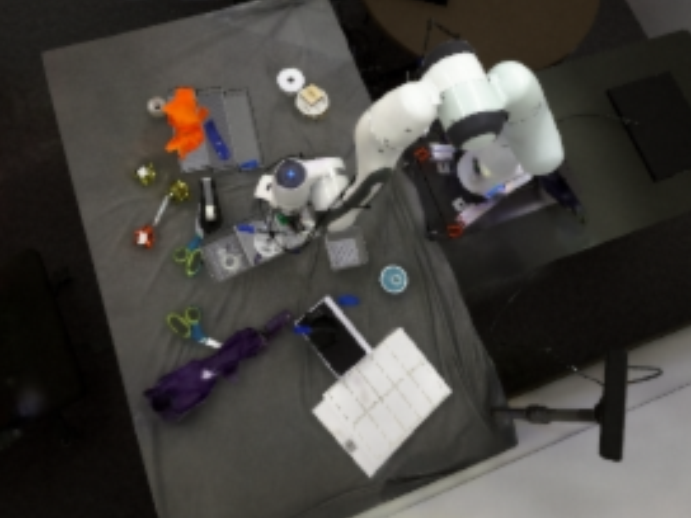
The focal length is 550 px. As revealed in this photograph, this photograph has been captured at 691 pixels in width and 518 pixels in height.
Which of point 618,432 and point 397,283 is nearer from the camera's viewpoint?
point 618,432

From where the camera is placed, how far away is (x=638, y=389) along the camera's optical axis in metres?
1.645

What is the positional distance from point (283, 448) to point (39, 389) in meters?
0.780

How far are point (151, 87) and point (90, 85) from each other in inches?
7.05

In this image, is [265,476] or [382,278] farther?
[382,278]

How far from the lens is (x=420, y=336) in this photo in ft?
5.147

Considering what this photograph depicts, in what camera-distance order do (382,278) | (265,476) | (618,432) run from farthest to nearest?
(382,278)
(265,476)
(618,432)

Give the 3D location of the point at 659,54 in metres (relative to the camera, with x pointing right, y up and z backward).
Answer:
(1.089, 0.721, -1.854)

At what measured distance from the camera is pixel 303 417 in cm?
149.3

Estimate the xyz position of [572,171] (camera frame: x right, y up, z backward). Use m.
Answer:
(0.711, 0.286, -1.709)

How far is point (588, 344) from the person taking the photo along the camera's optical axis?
7.782ft

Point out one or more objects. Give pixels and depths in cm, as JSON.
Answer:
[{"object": "purple umbrella", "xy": [189, 387], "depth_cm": 139.8}, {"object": "orange cloth", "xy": [179, 115], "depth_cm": 148.4}, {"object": "white label sheets", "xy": [384, 374], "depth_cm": 153.3}]

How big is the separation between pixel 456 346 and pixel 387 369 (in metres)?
0.205

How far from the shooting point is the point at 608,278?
96.14 inches

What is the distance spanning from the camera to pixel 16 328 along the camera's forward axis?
169.7 centimetres

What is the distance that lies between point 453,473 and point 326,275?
2.013 ft

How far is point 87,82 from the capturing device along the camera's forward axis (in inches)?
63.26

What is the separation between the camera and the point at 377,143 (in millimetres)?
1066
